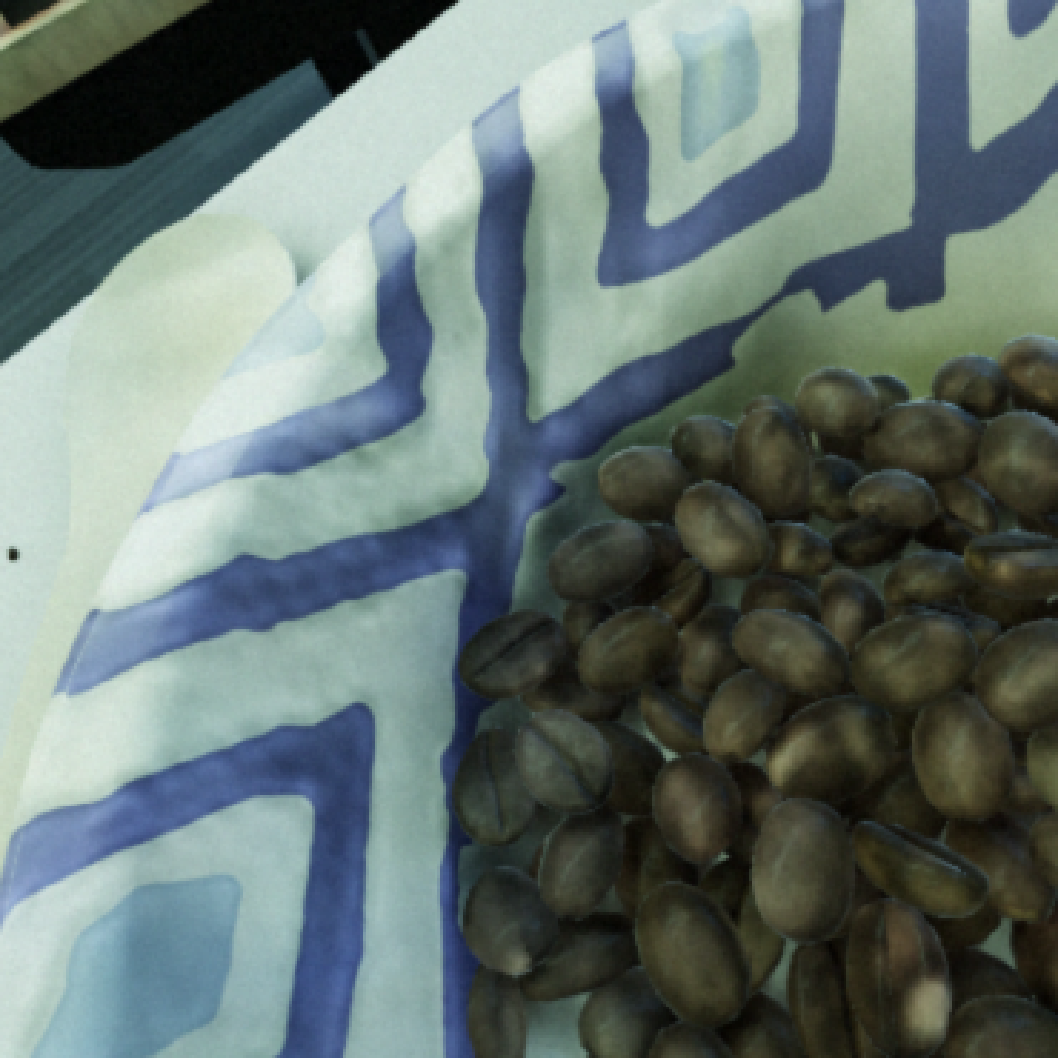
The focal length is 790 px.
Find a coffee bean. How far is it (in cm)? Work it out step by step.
Pixel: (561, 759)
Opposite edges: (526, 723), (606, 803)
Apparent size = √((606 - 526)² + (803 - 723)²) = 113 px
Actual size ≈ 1.0 cm
Distance = focal length · actual size / apparent size = 790 · 1.0 / 113 = 7.0 cm
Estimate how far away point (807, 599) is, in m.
0.078
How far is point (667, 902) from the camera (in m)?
0.065
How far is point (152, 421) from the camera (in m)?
0.113
